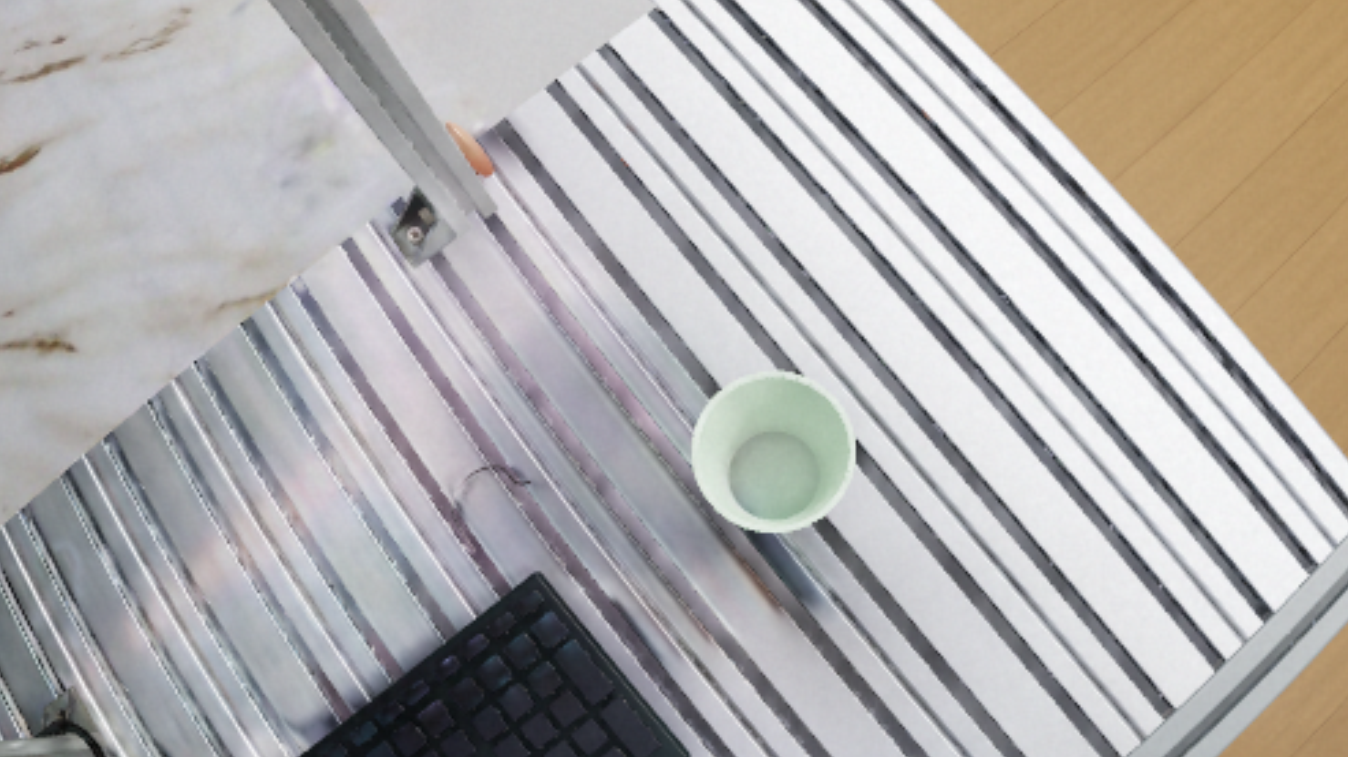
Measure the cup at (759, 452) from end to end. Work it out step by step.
Physical size ≈ 7.8 cm
Edges: (691, 452), (855, 452)
Size in the image = 855 - 691 = 164 px
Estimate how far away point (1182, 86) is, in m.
1.478
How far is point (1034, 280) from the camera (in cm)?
64.3
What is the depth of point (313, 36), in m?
0.454
